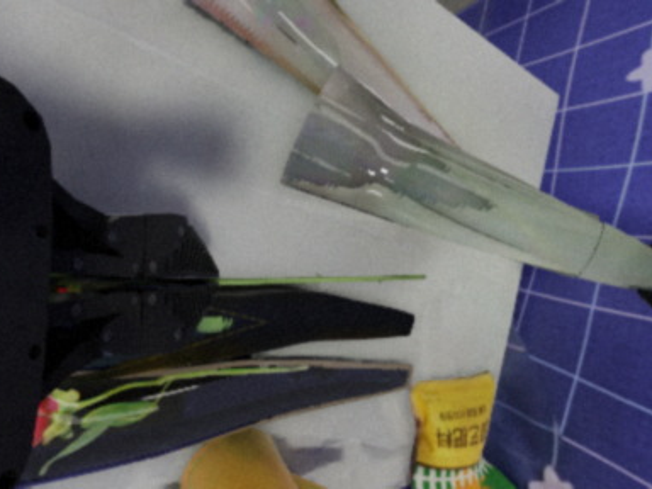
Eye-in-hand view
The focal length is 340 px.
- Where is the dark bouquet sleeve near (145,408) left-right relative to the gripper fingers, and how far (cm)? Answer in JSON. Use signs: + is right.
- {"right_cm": -5.9}
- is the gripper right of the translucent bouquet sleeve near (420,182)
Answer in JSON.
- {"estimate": false}
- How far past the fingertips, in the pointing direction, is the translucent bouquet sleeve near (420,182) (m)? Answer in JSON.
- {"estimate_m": 0.105}
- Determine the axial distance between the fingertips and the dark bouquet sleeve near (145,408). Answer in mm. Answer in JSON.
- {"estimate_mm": 53}
